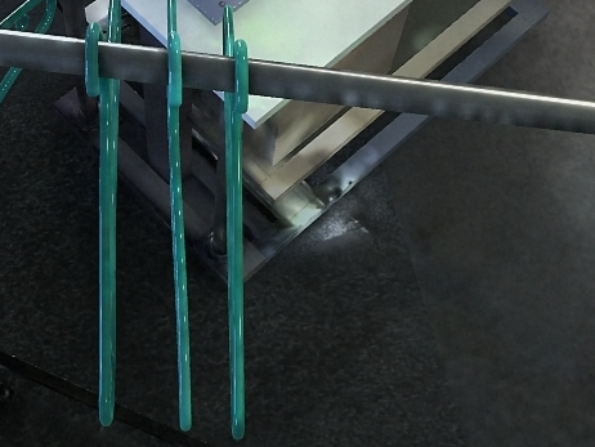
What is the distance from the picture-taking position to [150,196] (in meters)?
2.411

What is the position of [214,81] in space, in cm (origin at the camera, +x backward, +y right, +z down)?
(-76.3, -5.8, -9.9)

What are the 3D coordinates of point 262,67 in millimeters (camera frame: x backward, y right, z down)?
(-764, -25, -109)

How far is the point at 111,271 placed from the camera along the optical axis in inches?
35.90

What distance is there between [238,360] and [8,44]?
28.7 centimetres

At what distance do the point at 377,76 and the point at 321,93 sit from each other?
4.2 centimetres

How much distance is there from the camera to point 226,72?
29.97 inches

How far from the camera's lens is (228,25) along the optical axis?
990 mm

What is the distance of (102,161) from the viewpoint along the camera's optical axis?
0.842 m

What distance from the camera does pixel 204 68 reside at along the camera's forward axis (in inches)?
29.94

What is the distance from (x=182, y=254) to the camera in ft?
2.757

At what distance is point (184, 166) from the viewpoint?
2395 millimetres

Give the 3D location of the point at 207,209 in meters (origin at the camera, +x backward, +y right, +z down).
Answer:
(-2.431, -0.200, -0.032)

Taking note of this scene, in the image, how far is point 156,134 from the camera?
2.274 m
